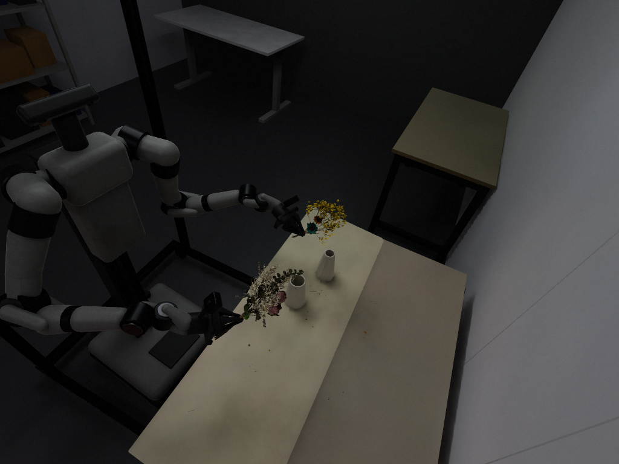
From the lens, the yellow flower bouquet near (311,229) is about 1128 millimetres away.
From the lens, the spot at (562,205) is about 1020 millimetres away.
From the lens, the white flower bouquet near (273,307) is about 853 millimetres away.
From the lens, the spot at (19,449) is about 1470 millimetres away.
From the lens, the spot at (399,145) is about 2143 millimetres away.
From the lens, the white vase near (327,273) is about 1292 millimetres away.
